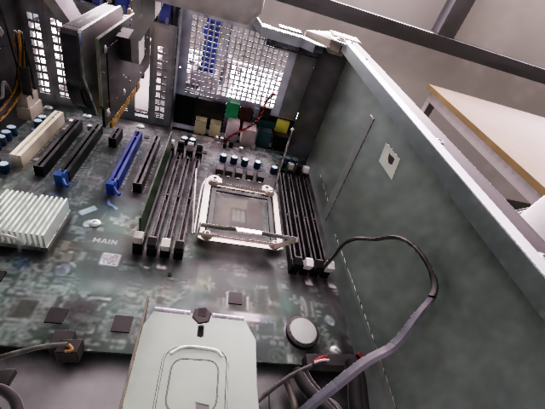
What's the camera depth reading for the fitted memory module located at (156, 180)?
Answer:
~280 mm
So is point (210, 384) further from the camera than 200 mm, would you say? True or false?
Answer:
false
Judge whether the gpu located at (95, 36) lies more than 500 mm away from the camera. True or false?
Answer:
false
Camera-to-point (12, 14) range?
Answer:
~310 mm
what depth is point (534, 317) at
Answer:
~125 mm
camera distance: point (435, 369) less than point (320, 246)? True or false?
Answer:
true
